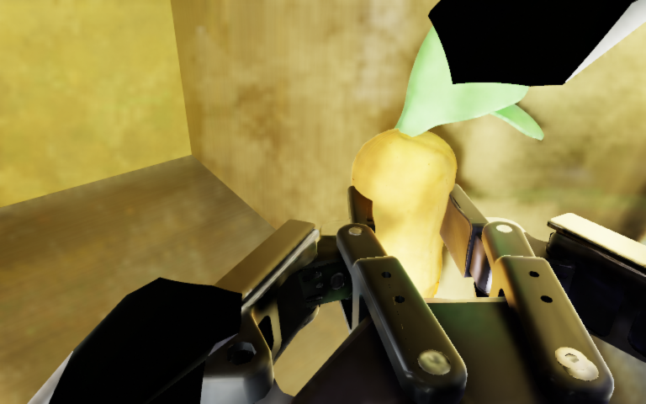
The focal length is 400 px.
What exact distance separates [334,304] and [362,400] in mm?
207

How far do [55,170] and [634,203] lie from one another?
40.8 centimetres

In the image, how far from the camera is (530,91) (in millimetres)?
145

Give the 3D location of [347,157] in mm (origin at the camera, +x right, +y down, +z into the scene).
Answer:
(15, -26, 236)

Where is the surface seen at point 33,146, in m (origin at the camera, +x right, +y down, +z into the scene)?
(-0.243, -0.046, 0.334)

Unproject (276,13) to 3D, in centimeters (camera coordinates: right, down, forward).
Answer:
(-2.8, -11.4, 24.3)

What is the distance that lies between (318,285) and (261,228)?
8.85 inches

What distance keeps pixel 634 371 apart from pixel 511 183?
0.095 m

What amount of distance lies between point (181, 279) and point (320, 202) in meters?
0.115

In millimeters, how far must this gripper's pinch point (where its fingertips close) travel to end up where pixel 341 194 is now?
85

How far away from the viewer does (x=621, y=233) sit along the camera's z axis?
5.43 inches

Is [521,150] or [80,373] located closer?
[80,373]

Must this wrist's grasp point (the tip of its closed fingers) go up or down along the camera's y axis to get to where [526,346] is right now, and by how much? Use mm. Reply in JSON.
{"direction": "down", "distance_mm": 29}

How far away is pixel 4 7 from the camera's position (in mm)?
282

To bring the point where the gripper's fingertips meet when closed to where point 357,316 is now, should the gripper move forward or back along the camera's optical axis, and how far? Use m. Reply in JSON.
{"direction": "back", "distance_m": 0.064}

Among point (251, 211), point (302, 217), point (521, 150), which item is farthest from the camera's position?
point (251, 211)

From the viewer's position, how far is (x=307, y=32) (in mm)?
227

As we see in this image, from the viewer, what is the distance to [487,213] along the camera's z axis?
176 millimetres

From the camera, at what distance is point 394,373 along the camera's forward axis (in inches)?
3.09

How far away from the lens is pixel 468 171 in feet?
0.577

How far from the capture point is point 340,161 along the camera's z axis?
0.795 feet

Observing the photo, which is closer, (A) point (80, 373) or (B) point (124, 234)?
(A) point (80, 373)

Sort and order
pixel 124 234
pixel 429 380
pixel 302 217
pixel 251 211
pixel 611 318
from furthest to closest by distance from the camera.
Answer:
1. pixel 251 211
2. pixel 124 234
3. pixel 302 217
4. pixel 611 318
5. pixel 429 380

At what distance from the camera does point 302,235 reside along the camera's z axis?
4.56 inches

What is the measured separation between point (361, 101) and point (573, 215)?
0.120 metres

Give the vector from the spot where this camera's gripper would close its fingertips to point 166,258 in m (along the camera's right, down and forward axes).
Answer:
(-0.153, 0.043, 0.132)

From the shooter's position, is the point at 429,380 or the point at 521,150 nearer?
the point at 429,380
